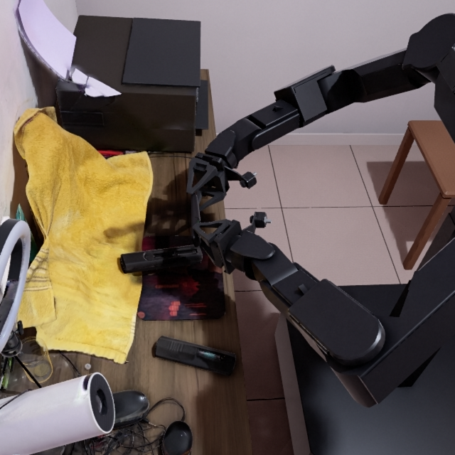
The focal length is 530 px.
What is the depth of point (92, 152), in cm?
131.8
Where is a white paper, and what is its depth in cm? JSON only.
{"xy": [57, 52], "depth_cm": 135.8}
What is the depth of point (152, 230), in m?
1.288
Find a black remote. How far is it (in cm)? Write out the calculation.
Pixel: (185, 256)
Endpoints: (120, 264), (201, 253)
Apparent size = √((201 - 120)² + (264 - 253)²) = 82 px
Real size ≈ 18.7 cm
Depth = focal length · real size / apparent size = 530 · 18.7 / 82 = 120.9 cm
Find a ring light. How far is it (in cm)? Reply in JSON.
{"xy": [10, 237], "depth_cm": 75.4}
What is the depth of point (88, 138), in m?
1.425
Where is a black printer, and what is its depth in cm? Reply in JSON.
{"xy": [131, 69], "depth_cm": 137.2}
